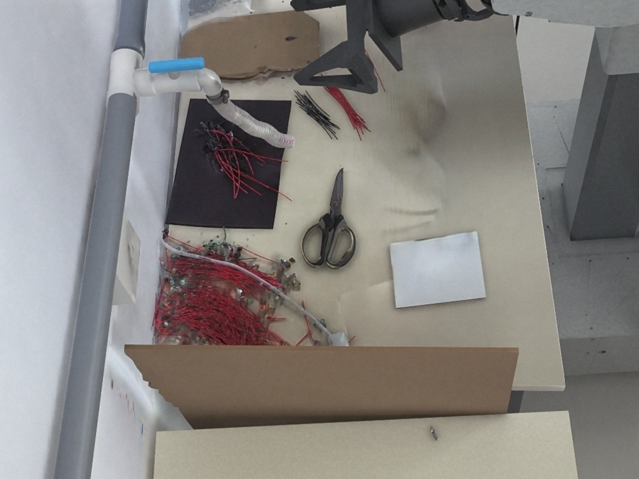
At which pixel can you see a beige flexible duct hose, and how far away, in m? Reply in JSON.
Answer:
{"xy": [277, 140], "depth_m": 1.231}

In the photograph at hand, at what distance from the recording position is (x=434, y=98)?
1.381 meters

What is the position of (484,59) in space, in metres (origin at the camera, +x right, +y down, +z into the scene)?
(0.233, -0.255, 1.403)

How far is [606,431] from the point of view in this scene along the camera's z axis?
1.880 metres

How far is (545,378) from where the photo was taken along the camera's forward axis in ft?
3.860

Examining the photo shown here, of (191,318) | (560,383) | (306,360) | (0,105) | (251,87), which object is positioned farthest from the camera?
(251,87)

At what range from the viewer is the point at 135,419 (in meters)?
1.149

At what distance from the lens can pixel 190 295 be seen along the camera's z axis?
4.177 feet

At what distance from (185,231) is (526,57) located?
4.105ft

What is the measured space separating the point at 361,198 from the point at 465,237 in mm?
150

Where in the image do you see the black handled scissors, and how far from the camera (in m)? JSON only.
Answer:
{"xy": [341, 224], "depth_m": 1.291}

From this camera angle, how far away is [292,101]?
4.610 feet

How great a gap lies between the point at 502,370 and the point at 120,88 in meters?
0.515

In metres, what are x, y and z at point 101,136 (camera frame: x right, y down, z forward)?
(-0.238, -0.112, 1.082)

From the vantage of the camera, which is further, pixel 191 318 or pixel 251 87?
pixel 251 87

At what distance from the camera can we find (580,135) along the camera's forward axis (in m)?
1.624

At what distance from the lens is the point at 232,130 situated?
139.2 centimetres

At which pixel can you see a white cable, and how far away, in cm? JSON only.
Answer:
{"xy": [337, 340], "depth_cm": 121.3}

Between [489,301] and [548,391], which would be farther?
[548,391]

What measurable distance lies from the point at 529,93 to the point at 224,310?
1.241 meters
